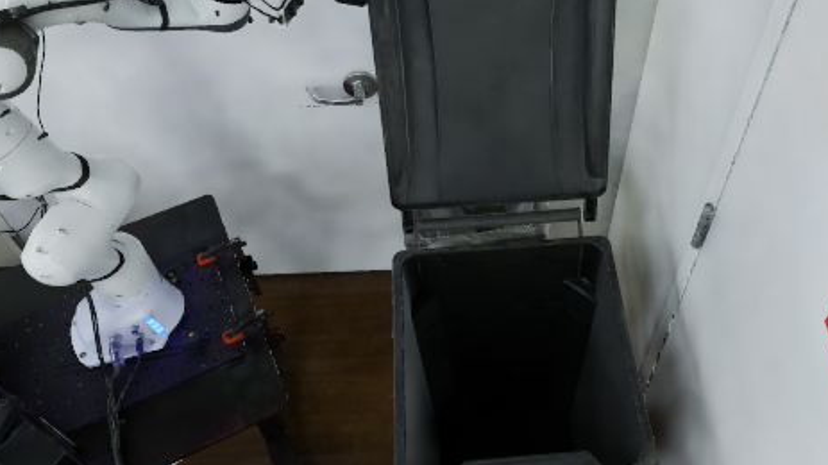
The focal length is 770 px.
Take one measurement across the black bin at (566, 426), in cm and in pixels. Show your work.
Actual size ≈ 47.0 cm
Opposite edges: (391, 268), (613, 256)
Apparent size = √((613 - 391)² + (268 - 256)²) = 222 px
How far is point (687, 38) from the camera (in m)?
1.568
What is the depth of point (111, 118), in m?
2.009
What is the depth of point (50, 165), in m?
1.237
